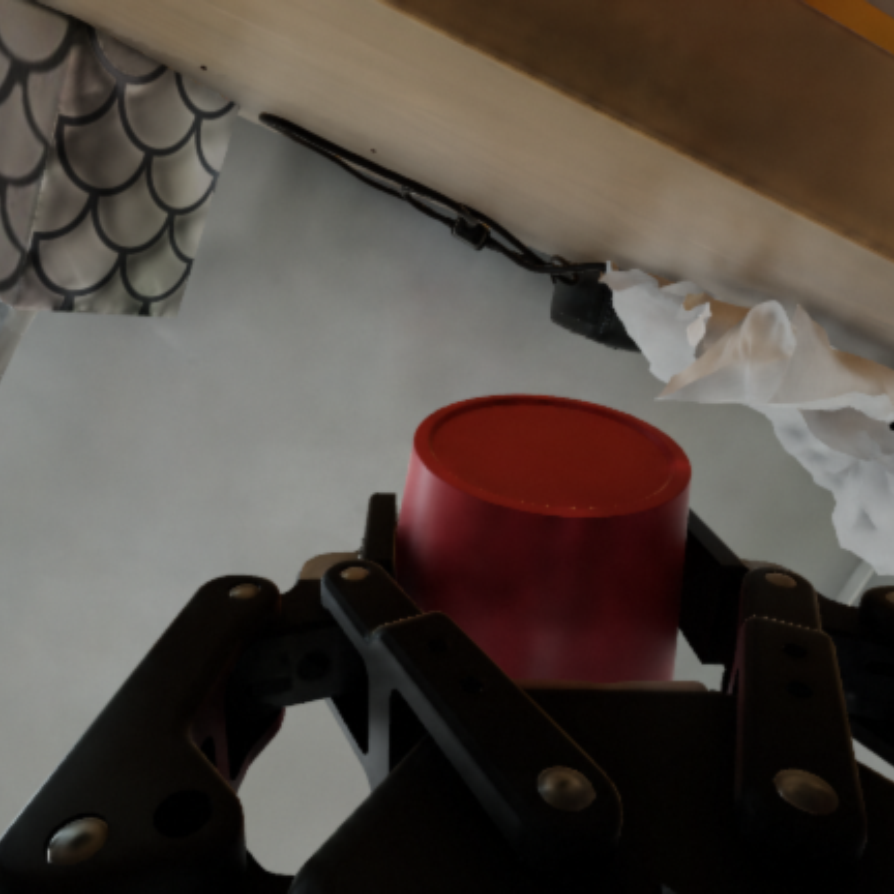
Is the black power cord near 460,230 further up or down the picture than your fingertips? Up.
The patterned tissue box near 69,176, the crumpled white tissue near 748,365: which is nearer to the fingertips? The crumpled white tissue.
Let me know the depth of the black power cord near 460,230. 419 mm.
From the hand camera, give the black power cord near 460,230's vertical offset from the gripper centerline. Up: 68 mm.
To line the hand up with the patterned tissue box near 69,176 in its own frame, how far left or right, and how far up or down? Left: 185 mm and up: 93 mm.
